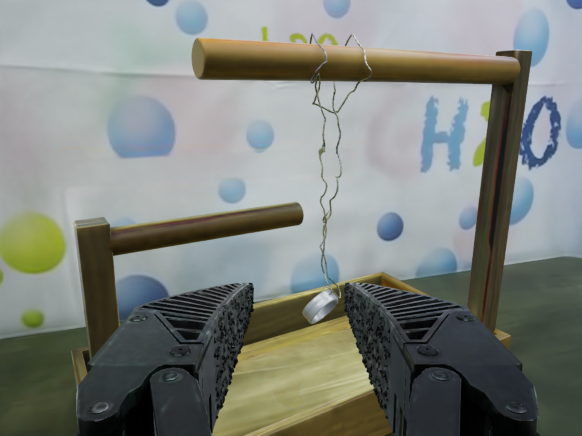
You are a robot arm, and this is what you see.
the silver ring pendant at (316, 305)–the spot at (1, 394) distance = 26.7cm.
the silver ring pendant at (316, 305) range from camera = 26.4cm.
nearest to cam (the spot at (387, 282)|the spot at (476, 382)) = The spot at (476, 382).
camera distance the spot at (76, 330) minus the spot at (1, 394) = 9.3cm.
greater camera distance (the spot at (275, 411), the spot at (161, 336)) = The spot at (275, 411).
